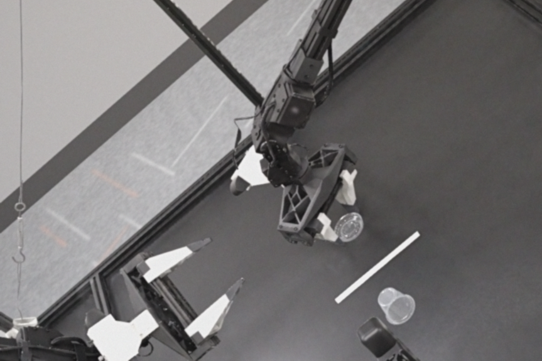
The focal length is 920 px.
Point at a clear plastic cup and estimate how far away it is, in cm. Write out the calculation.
Pixel: (399, 303)
Edges: (378, 299), (411, 314)
Span in pixels = √((411 − 378)² + (314 − 299)²) = 36 px
Actual span ≈ 4.8 cm
Depth = focal length × actual span ÷ span in pixels = 920 × 4.8 ÷ 36 = 122.7 cm
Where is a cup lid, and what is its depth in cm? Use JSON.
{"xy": [348, 226], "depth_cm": 133.8}
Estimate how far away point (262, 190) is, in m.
1.526
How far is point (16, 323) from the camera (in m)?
1.625
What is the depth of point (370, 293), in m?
1.254
